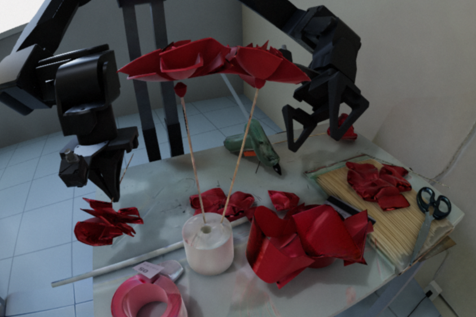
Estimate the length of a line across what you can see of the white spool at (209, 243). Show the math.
True size ≈ 5.6 cm
Edges: (184, 246), (233, 241)
Apparent size = sqrt((233 - 184)^2 + (246 - 241)^2) = 49 px
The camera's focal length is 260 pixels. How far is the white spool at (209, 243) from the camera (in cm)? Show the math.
Distance from the camera = focal length * true size / apparent size = 260 * 5.6 / 49 = 29.7 cm
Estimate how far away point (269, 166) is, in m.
0.45
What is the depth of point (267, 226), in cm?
30.2
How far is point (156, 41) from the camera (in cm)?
79.7
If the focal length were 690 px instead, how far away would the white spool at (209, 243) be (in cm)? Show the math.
Distance from the camera = focal length * true size / apparent size = 690 * 5.6 / 49 = 78.9 cm
